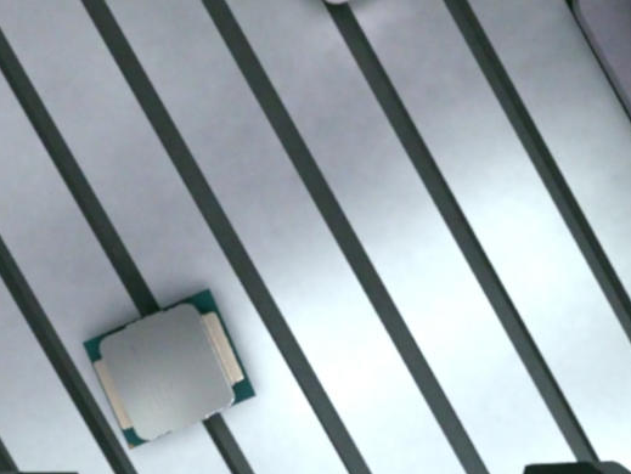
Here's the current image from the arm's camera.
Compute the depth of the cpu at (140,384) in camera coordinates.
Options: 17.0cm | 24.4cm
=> 17.0cm
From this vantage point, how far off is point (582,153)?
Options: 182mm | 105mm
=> 182mm
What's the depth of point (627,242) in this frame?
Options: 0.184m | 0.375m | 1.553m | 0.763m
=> 0.184m
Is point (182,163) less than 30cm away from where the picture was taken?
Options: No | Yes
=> Yes
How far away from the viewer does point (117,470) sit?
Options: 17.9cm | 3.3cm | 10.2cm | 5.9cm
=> 17.9cm
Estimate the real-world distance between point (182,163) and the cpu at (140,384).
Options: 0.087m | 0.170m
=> 0.087m
